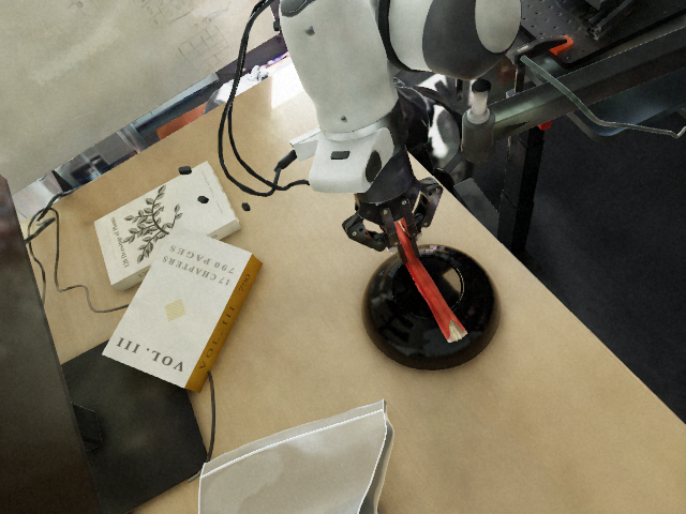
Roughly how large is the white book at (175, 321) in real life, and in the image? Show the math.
Real span ≈ 22.5 cm
Edge pixels: (150, 374), (216, 239)
Apparent span = sqrt((216 - 150)^2 + (374 - 239)^2) = 150 px
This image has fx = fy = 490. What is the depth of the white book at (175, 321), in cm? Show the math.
Distance = focal length * real span / apparent span = 490 * 22.5 / 150 = 73.5 cm
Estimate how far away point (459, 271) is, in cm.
67.1
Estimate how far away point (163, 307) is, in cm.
74.1
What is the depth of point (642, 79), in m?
0.407
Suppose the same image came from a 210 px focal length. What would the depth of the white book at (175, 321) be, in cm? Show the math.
Distance = focal length * real span / apparent span = 210 * 22.5 / 150 = 31.5 cm
